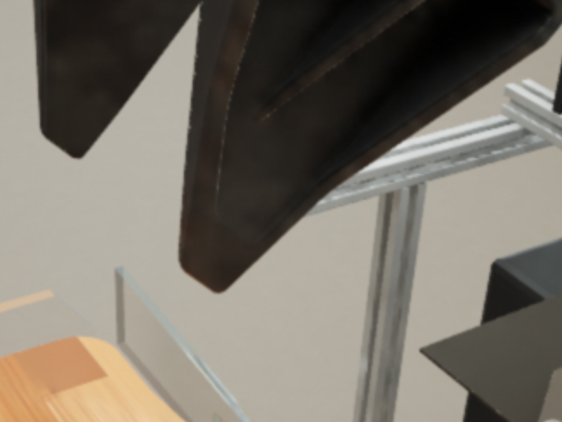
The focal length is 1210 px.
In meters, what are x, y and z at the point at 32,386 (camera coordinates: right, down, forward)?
(-0.105, 0.074, 0.502)

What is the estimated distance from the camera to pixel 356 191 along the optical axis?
2.312 feet

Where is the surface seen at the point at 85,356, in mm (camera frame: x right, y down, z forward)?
(-85, 63, 521)

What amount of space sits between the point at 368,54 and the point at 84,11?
0.235 feet

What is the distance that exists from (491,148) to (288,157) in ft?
1.835

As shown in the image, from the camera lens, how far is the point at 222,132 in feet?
0.670

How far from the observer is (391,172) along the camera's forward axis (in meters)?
0.712

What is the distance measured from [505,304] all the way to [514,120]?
11.6cm

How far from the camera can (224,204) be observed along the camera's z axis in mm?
214

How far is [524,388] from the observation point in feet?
1.596

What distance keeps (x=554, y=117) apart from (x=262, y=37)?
0.557m

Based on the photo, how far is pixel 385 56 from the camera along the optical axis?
217mm

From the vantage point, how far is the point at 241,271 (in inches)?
8.87

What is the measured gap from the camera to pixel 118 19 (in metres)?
0.262

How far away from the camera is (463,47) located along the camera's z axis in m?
0.217

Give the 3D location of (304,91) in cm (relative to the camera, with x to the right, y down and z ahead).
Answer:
(0.4, -2.1, 21.1)
